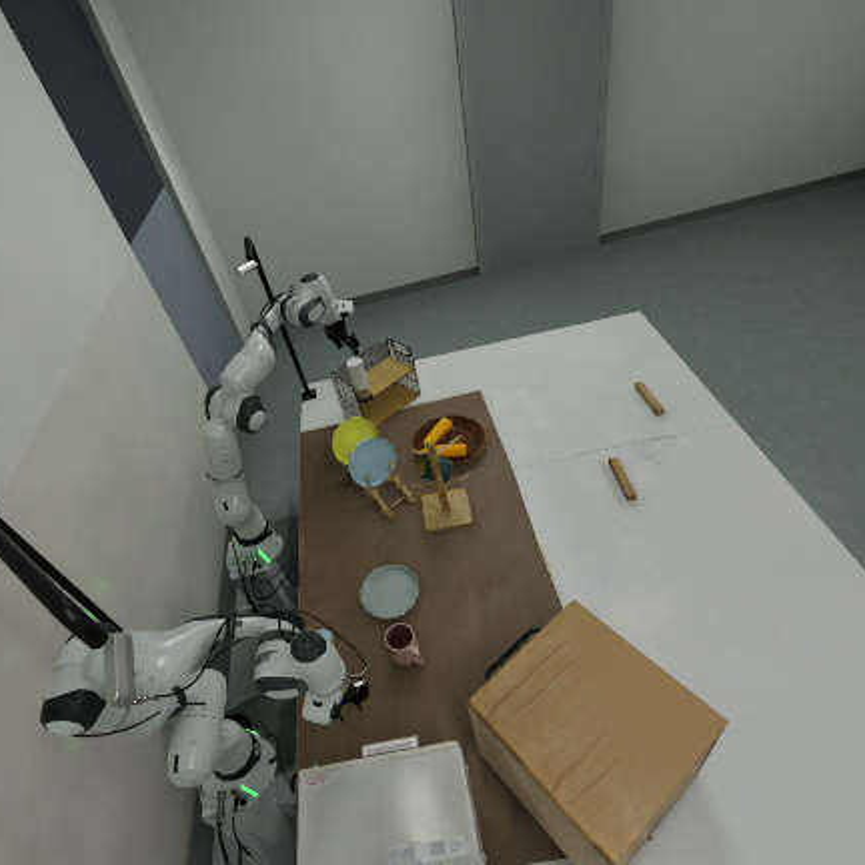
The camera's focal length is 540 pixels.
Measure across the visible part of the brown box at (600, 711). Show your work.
Real size ≈ 41.5 cm
Edge pixels: (526, 806), (645, 655)
Size in the image = √((645 − 526)² + (806 − 655)²) = 192 px
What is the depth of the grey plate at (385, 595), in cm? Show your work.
Real size ≈ 18.5 cm
Edge pixels: (360, 591), (418, 591)
Size in the image = 418 − 360 = 58 px
Depth = focal length × real size ÷ size in the image = 540 × 18.5 ÷ 58 = 172.2 cm
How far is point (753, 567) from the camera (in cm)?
152.5
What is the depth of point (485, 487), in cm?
193.0
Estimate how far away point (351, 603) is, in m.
1.700
